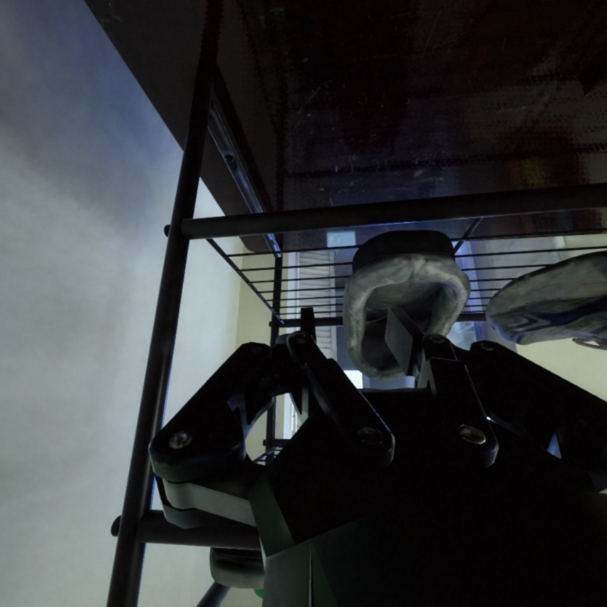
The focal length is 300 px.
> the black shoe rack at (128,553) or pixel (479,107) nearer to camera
The closer one is the black shoe rack at (128,553).
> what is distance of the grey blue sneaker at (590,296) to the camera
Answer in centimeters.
I'd estimate 22.0 cm.
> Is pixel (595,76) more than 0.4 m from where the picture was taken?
No
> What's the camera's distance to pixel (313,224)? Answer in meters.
About 0.187 m.
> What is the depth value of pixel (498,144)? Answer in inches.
The camera is 12.3 in from pixel (498,144).
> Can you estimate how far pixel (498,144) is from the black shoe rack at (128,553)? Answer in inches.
Around 17.4 in.
